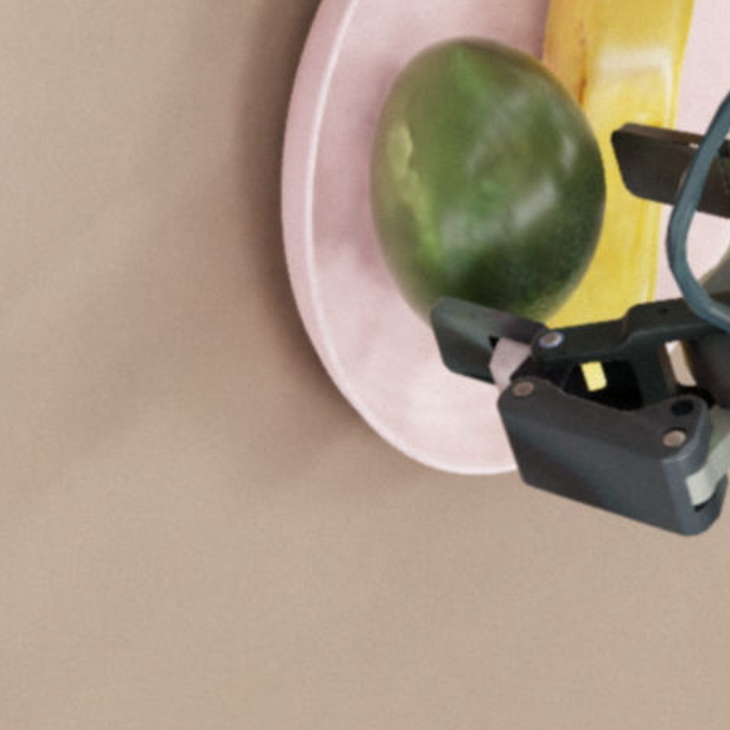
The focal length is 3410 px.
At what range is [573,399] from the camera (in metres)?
0.84

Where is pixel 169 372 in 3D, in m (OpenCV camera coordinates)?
(-0.052, 0.002, 0.909)

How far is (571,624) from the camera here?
1.07m

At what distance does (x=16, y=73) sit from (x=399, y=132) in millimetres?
116

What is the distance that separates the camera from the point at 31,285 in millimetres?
864

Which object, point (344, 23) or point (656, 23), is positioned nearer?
point (344, 23)

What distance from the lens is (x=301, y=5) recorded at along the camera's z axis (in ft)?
2.99

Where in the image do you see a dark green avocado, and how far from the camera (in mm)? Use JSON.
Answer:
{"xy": [467, 113], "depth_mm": 895}

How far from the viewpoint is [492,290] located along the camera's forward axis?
909 millimetres

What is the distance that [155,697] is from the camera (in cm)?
93.9

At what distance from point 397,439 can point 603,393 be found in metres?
0.08

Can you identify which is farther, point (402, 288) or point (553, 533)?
point (553, 533)

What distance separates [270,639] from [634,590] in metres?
0.17

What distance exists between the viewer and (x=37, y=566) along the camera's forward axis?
892mm

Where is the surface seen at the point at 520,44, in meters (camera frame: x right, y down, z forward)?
(0.045, -0.092, 0.976)

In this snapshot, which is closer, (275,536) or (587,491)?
(587,491)

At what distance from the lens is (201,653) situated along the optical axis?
948 millimetres

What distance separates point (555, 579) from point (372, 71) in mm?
204
